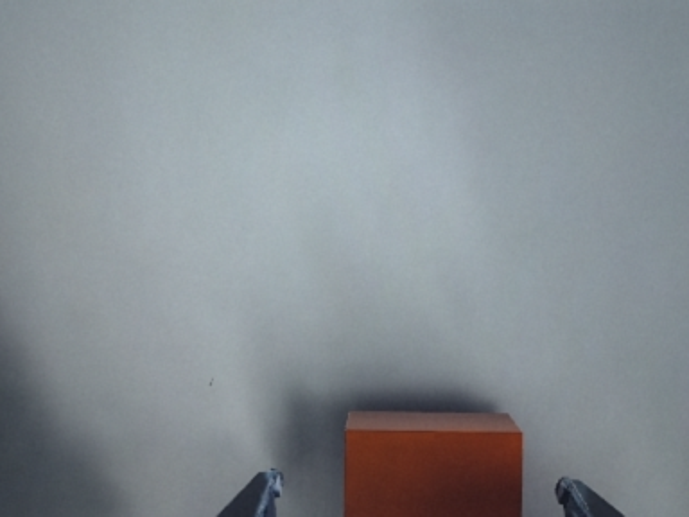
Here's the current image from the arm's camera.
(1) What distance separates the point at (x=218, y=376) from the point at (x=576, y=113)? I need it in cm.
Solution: Approx. 8.8 cm
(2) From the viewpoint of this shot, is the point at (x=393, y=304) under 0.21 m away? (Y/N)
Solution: Y
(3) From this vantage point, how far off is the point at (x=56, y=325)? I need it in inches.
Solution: Approx. 5.5 in
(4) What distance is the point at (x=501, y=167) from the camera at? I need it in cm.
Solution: Approx. 13.1 cm
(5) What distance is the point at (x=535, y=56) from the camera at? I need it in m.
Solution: Approx. 0.129 m
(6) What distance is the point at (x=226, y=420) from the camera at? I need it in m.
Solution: Approx. 0.138 m
